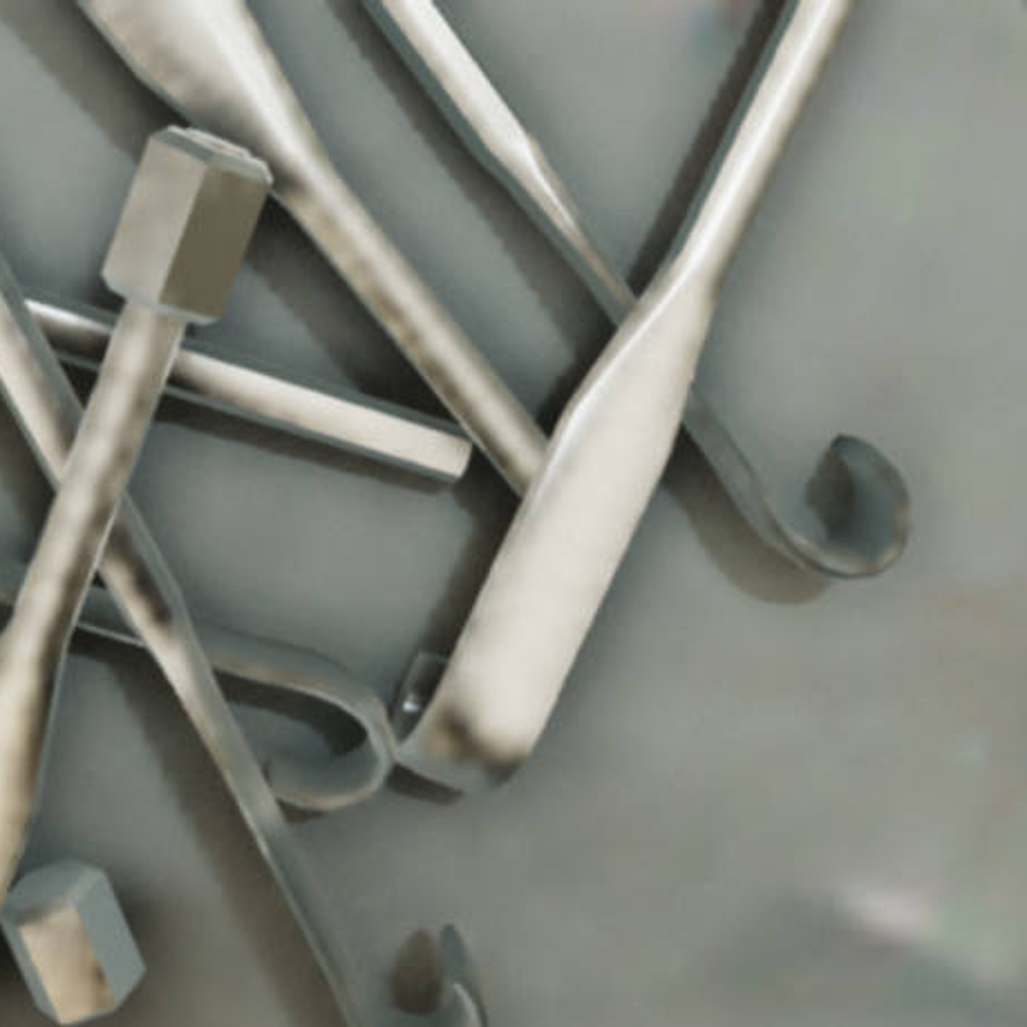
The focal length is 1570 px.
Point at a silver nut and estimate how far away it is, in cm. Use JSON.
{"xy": [77, 905], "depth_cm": 14.6}
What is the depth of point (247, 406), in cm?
13.8
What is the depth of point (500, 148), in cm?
13.5
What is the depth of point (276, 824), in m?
0.14
